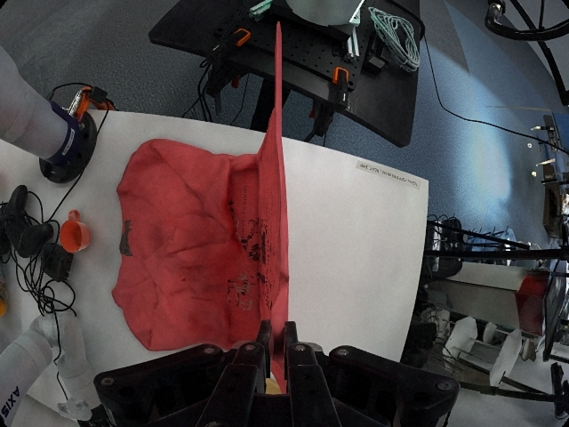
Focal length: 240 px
The orange-red cup at column 73, row 241 lies at roughly 13 in from the camera.
The red cloth at column 181, row 229 lies at roughly 15 in from the camera.
The point at column 135, row 47 lies at roughly 42 in from the camera.
The black game controller at column 23, row 237 lies at roughly 10 in from the camera.
The point at column 280, row 346 lies at roughly 5 in from the camera.
